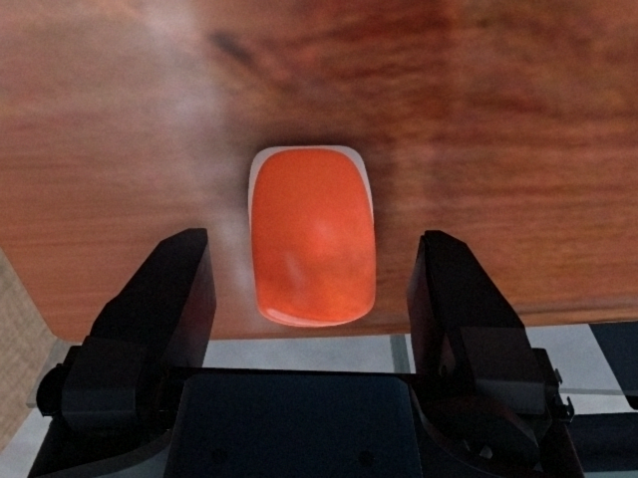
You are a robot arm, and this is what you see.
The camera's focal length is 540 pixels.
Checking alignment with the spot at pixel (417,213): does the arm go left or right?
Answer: Right, that's it.
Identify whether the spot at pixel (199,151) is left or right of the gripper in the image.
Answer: Looks like left.
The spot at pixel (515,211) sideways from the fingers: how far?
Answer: From here, 2.4 in right.
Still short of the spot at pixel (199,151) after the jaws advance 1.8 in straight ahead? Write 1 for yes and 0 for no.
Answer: 0
